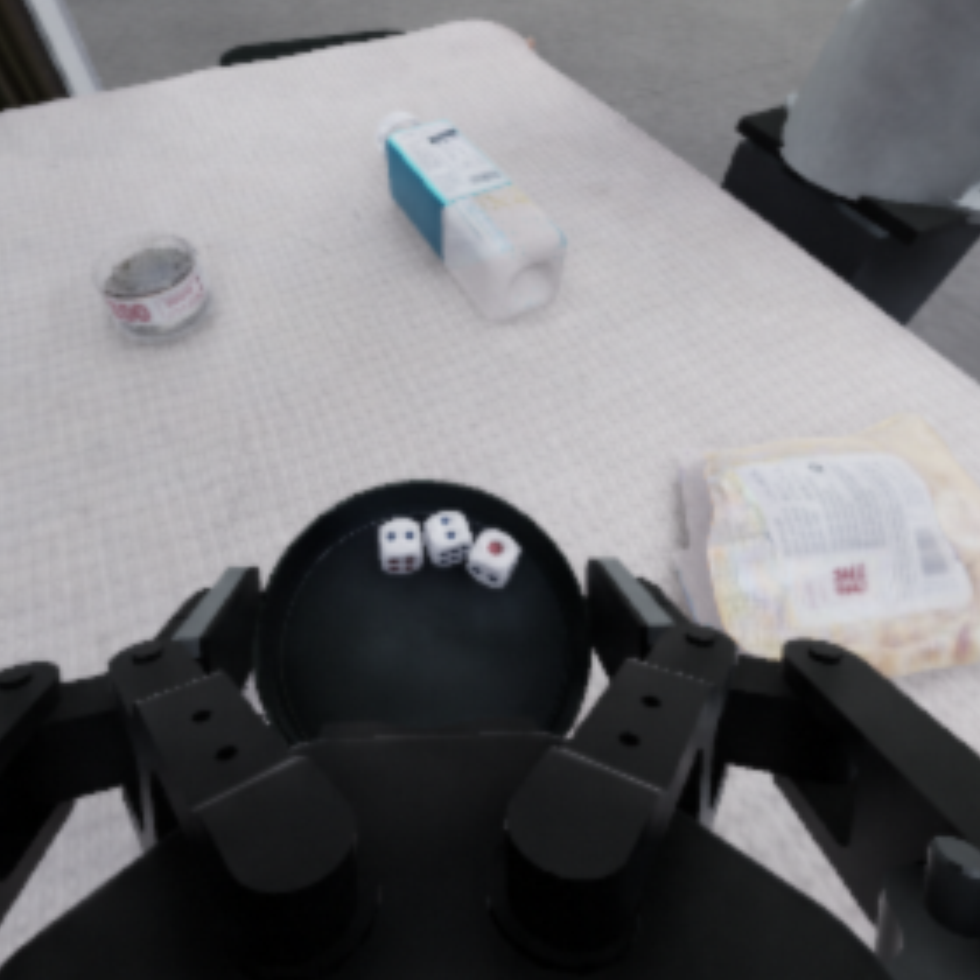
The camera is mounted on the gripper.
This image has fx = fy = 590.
the clear plastic bottle seen at column 470, row 194 to the small round jar seen at column 162, row 274 dist (cm):
18.3
the clear plastic bottle seen at column 470, row 194 width estimate (cm):
6.1
the small round jar seen at column 162, row 274 width across (cm):
5.7
the clear plastic bottle seen at column 470, row 194 depth (cm):
34.7
depth reading for the small round jar seen at column 162, row 274 (cm):
33.4
